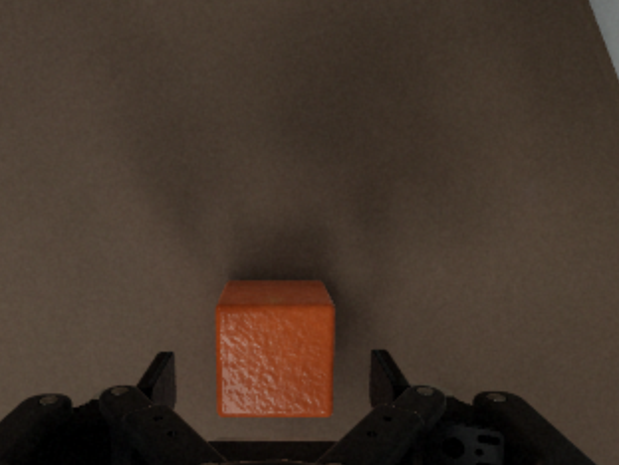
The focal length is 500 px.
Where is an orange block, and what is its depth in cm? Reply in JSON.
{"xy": [258, 364], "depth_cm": 20.6}
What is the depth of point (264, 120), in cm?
24.0
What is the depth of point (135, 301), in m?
0.253
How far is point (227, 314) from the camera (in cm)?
20.3
